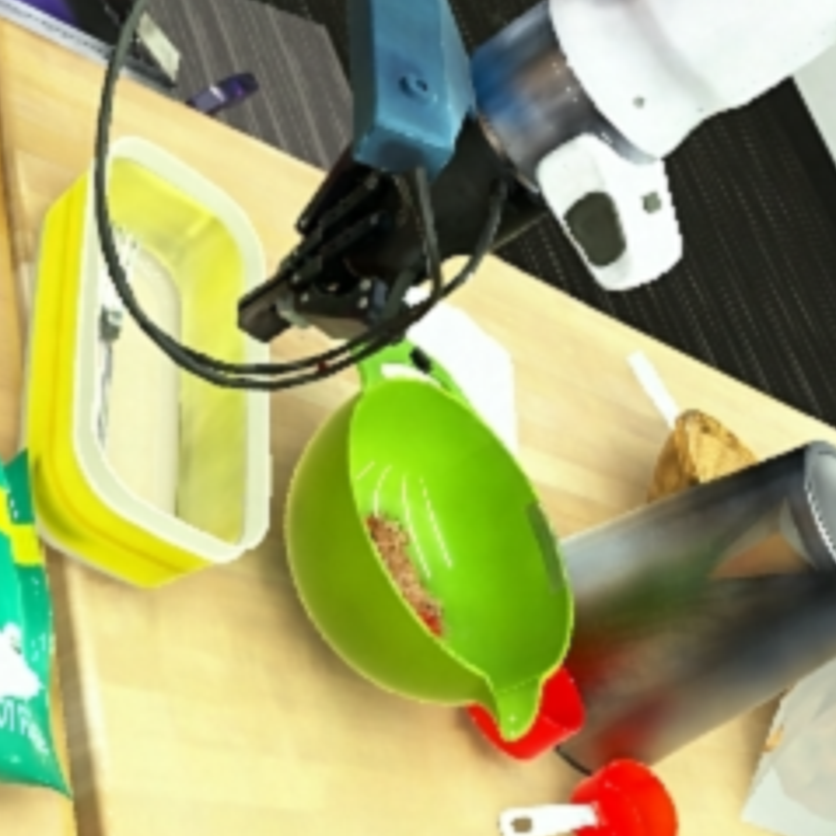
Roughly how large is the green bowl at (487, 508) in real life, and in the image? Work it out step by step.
True span ≈ 18.6 cm
Edges: (321, 426), (540, 695)
Apparent span = sqrt((540 - 321)^2 + (695 - 426)^2) = 347 px
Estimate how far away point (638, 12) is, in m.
0.718
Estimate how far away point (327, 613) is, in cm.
90.4
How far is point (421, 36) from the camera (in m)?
0.746
